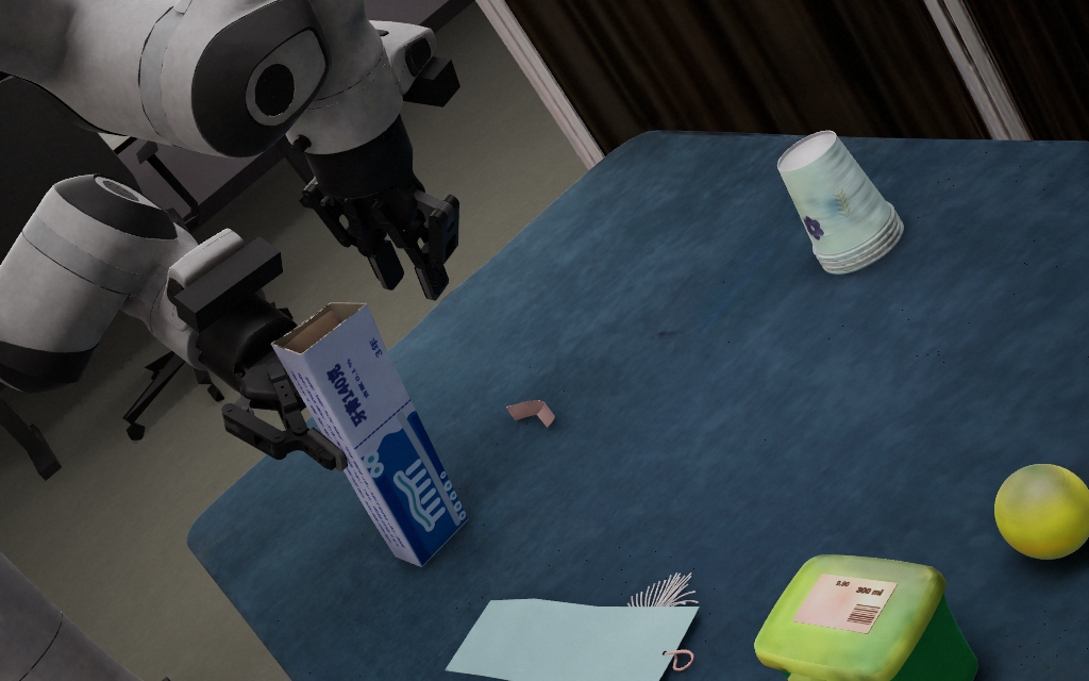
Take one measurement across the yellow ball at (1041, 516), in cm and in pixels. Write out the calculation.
Actual size ≈ 5.0 cm
Edge pixels: (1041, 463), (1041, 559)
Size in the image = 559 − 463 = 96 px
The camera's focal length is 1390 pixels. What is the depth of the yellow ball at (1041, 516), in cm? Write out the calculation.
Distance from the camera = focal length × actual size ÷ size in the image = 1390 × 5.0 ÷ 96 = 72.4 cm
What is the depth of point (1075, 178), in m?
1.021
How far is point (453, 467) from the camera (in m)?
1.242
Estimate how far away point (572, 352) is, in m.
1.286
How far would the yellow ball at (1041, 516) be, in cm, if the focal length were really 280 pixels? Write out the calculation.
Distance from the camera = focal length × actual size ÷ size in the image = 280 × 5.0 ÷ 96 = 14.6 cm
